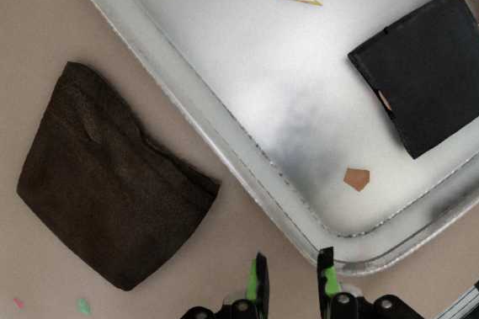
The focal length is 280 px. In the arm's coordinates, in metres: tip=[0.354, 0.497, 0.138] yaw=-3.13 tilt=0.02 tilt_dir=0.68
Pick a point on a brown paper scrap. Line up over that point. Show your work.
Brown paper scrap: pixel (359, 178)
Where the gripper would land: (289, 225)
Error right in the picture ≈ 0.050 m
Error up in the picture ≈ 0.035 m
Picture right, in the arm's axes = (cos(yaw), sin(yaw)) = (cos(-3.13), sin(-3.13)) = (-1.000, -0.012)
Picture up, in the arm's axes = (-sin(yaw), cos(yaw)) = (0.012, -1.000)
Move = error right * picture right + error up * picture up = 0.050 * (-1.000, -0.012) + 0.035 * (0.012, -1.000) = (-0.050, -0.036) m
New position = tip + move = (0.354, 0.497) + (-0.050, -0.036) = (0.304, 0.461) m
Distance to move = sqrt((-0.050)^2 + (-0.036)^2) = 0.062 m
Lined up before the move (within 0.02 m)? 0.062 >= 0.02, so no
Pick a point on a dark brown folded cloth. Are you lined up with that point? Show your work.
Dark brown folded cloth: pixel (78, 190)
Where the gripper would land: (289, 225)
Error right in the picture ≈ -0.171 m
Error up in the picture ≈ 0.045 m
Picture right, in the arm's axes = (cos(yaw), sin(yaw)) = (cos(-3.13), sin(-3.13)) = (-1.000, -0.012)
Picture up, in the arm's axes = (-sin(yaw), cos(yaw)) = (0.012, -1.000)
Move = error right * picture right + error up * picture up = -0.171 * (-1.000, -0.012) + 0.045 * (0.012, -1.000) = (0.172, -0.043) m
New position = tip + move = (0.354, 0.497) + (0.172, -0.043) = (0.526, 0.454) m
Distance to move = sqrt(0.172^2 + (-0.043)^2) = 0.177 m
Lined up (within 0.02 m)? 0.177 >= 0.02, so no
